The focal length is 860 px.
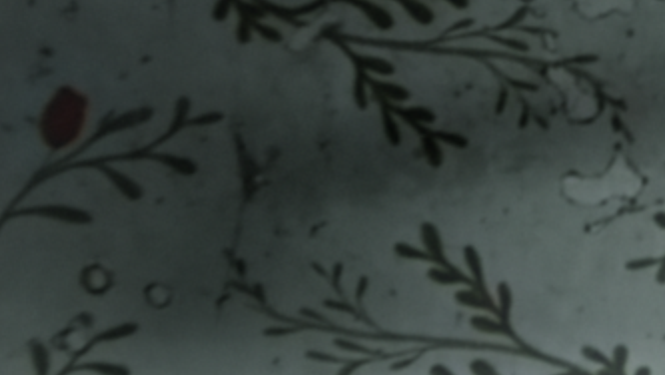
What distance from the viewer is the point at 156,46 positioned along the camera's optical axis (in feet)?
0.512

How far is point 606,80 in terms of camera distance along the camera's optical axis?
15.6 cm

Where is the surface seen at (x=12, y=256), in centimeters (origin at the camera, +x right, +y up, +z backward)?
(-5.9, -1.3, -16.3)

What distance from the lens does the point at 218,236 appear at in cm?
16.2

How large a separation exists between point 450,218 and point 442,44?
3.2cm

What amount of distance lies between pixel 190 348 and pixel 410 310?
42 millimetres

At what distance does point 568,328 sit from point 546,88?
0.150 feet

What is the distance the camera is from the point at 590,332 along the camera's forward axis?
0.540 feet

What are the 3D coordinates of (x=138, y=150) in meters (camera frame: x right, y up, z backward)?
(-0.035, 0.007, -0.160)

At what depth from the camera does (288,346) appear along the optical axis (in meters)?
0.166

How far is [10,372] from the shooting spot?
168mm

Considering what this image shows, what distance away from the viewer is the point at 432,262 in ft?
0.533

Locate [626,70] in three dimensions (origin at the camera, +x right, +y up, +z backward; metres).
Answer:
(0.054, 0.021, -0.156)

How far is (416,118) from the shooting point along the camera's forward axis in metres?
0.158

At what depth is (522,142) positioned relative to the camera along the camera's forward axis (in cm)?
15.8

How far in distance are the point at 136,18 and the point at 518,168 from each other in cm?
7.5

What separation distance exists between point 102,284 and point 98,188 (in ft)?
0.060
